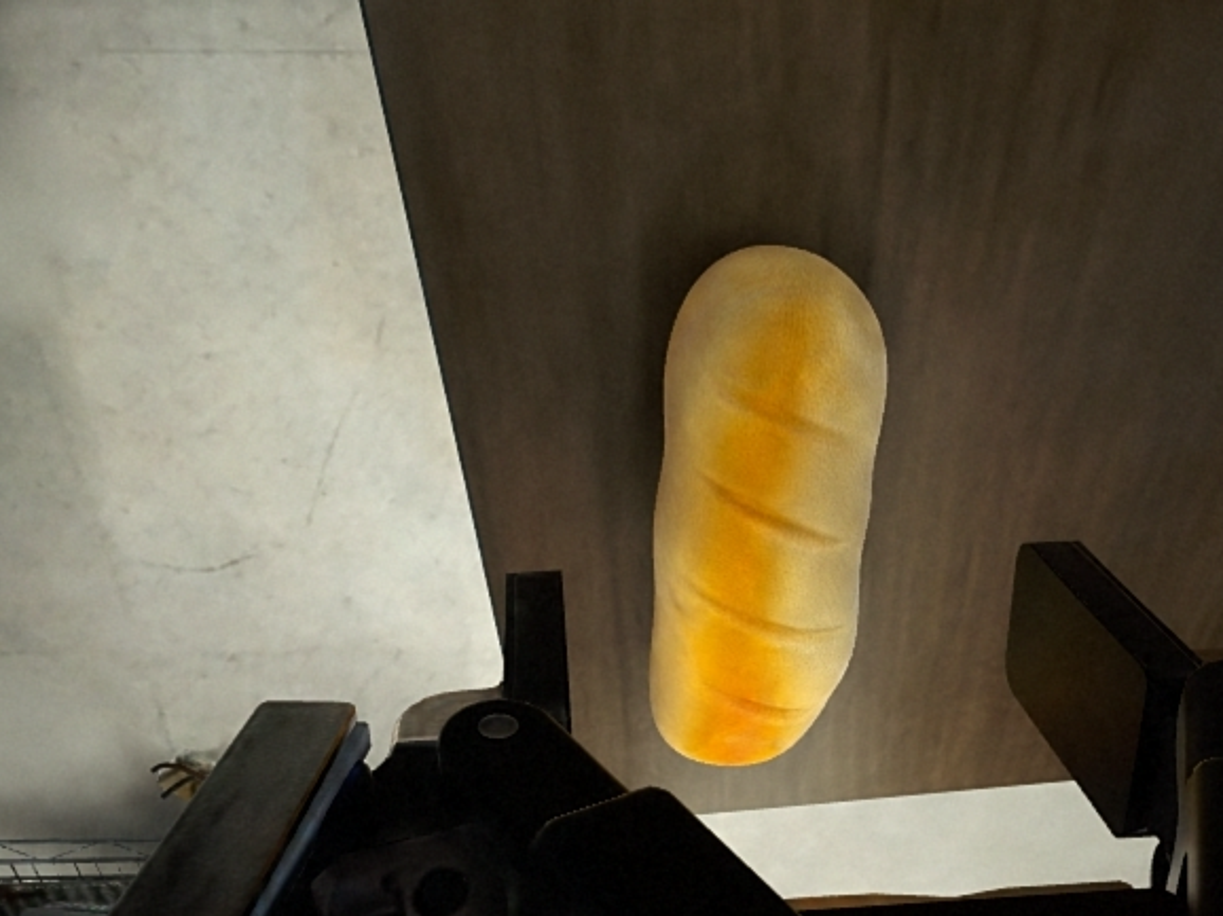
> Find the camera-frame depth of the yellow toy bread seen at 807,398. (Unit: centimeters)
The depth is 15.7 cm.
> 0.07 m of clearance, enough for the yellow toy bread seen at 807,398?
Yes.
